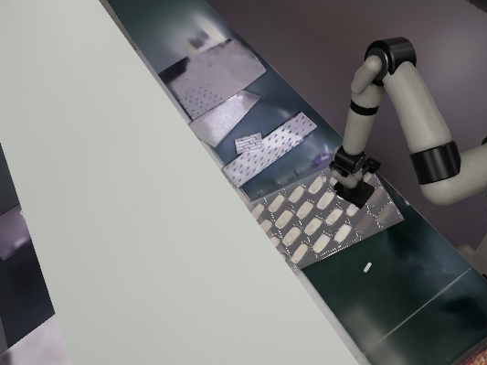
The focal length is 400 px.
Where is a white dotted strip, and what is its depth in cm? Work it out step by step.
Location: (281, 145)
Endpoints: (228, 178), (309, 119)
Size in the image = √((309 − 228)² + (178 − 119)²) = 100 px
Real size ≈ 36.5 cm
Distance from the camera = focal length × real size / size in the image = 400 × 36.5 / 100 = 146.0 cm
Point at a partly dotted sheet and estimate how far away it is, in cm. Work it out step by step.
Location: (187, 73)
Endpoints: (175, 98), (205, 76)
Size in the image = √((205 − 175)² + (98 − 76)²) = 37 px
Real size ≈ 15.3 cm
Distance from the camera = focal length × real size / size in the image = 400 × 15.3 / 37 = 165.4 cm
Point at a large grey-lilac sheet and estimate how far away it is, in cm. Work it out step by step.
Location: (232, 77)
Endpoints: (207, 80), (248, 49)
Size in the image = √((248 − 207)² + (80 − 49)²) = 51 px
Real size ≈ 22.2 cm
Distance from the camera = focal length × real size / size in the image = 400 × 22.2 / 51 = 174.1 cm
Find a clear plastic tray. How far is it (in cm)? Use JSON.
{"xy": [364, 224], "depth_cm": 122.5}
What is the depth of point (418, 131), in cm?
74.3
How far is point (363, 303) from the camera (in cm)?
112.7
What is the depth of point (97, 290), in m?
0.747
